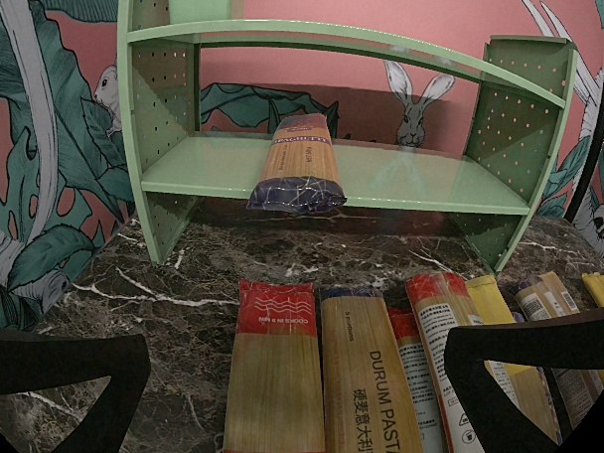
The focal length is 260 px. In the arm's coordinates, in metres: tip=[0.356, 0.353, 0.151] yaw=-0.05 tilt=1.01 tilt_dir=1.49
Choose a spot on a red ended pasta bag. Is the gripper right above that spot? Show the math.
Red ended pasta bag: at (289, 440)
Spot straight below the gripper: (283, 432)
Gap right in the picture ~ 0.004 m
Gap up in the picture ~ -0.007 m
Picture right, in the arm's axes = (cos(yaw), sin(yaw)) = (cos(-0.05), sin(-0.05)) = (0.999, -0.050)
Picture up, in the arm's axes = (-sin(yaw), cos(yaw)) = (0.050, 0.999)
Move = gap right * picture right + gap up * picture up = 0.004 * (0.999, -0.050) + (-0.007) * (0.050, 0.999) = (0.004, -0.007) m
New position = tip + move = (0.356, 0.353) + (0.004, -0.007) = (0.360, 0.346) m
Distance to move = sqrt(0.004**2 + (-0.007)**2) = 0.008 m
Lined up (within 0.02 m)? 0.008 < 0.02, so yes
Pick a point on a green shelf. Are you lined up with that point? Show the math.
Green shelf: at (233, 155)
Spot straight below the gripper: (283, 432)
Gap right in the picture ~ -0.069 m
Gap up in the picture ~ 0.269 m
Picture right, in the arm's axes = (cos(yaw), sin(yaw)) = (cos(-0.05), sin(-0.05)) = (0.999, -0.050)
Picture up, in the arm's axes = (-sin(yaw), cos(yaw)) = (0.050, 0.999)
Move = gap right * picture right + gap up * picture up = -0.069 * (0.999, -0.050) + 0.269 * (0.050, 0.999) = (-0.055, 0.272) m
New position = tip + move = (0.356, 0.353) + (-0.055, 0.272) = (0.301, 0.625) m
Distance to move = sqrt((-0.055)**2 + 0.272**2) = 0.278 m
Lined up (within 0.02 m)? 0.278 >= 0.02, so no
